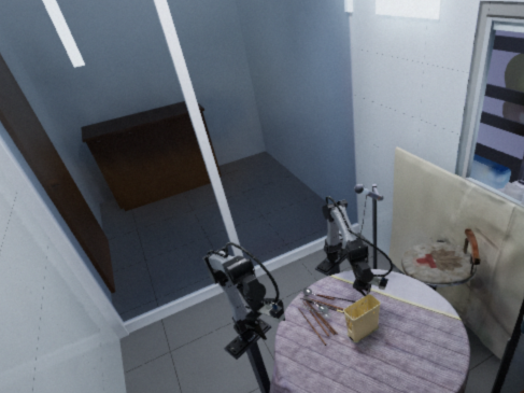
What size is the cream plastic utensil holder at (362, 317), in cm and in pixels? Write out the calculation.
Real size ≈ 16.4 cm
Opposite edges: (346, 328), (379, 308)
Apparent size = sqrt((379 - 346)^2 + (328 - 308)^2) = 39 px
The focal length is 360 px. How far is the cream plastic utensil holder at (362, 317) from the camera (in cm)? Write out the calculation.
Distance = focal length * real size / apparent size = 360 * 16.4 / 39 = 151.4 cm
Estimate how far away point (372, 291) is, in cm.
177.2
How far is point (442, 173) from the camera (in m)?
2.127
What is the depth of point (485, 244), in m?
2.030
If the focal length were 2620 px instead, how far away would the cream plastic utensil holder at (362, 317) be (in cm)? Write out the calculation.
Distance = focal length * real size / apparent size = 2620 * 16.4 / 39 = 1101.7 cm
